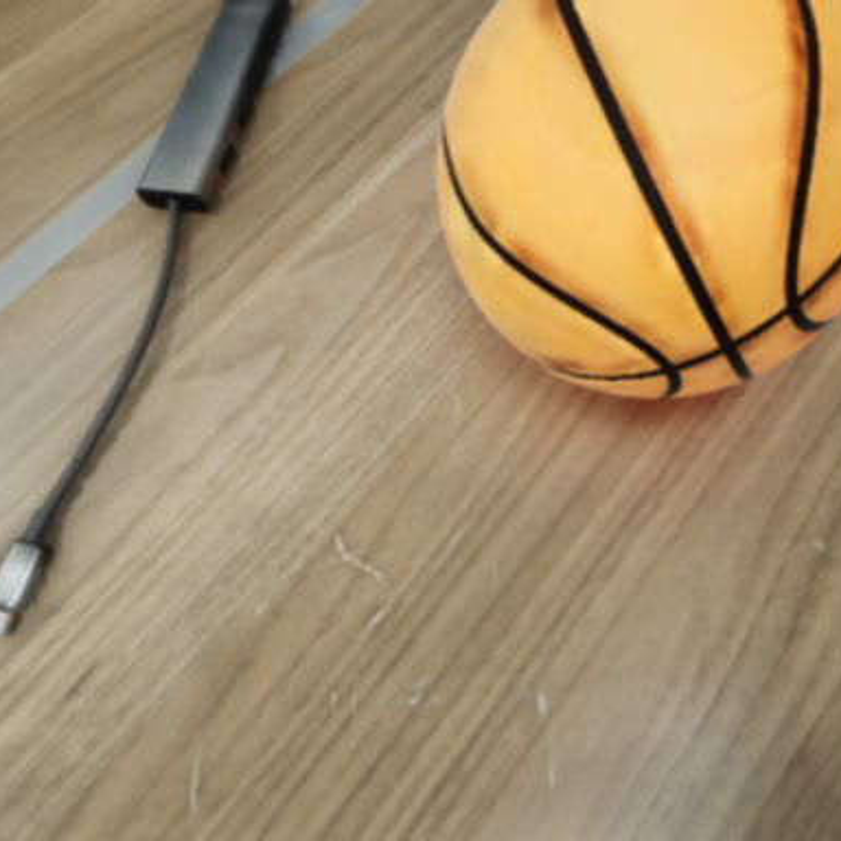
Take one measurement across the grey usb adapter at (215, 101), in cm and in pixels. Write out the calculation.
Actual span ≈ 2.9 cm
Opposite edges: (182, 87), (249, 116)
Apparent span = sqrt((249 - 182)^2 + (116 - 87)^2) = 73 px
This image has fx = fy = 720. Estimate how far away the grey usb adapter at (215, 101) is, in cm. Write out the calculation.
Distance from the camera = focal length * actual span / apparent span = 720 * 2.9 / 73 = 28.6 cm
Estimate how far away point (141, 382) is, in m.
0.25
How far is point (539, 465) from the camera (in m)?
0.23
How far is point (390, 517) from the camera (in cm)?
22.3
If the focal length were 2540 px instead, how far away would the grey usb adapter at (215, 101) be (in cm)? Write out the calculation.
Distance from the camera = focal length * actual span / apparent span = 2540 * 2.9 / 73 = 100.9 cm
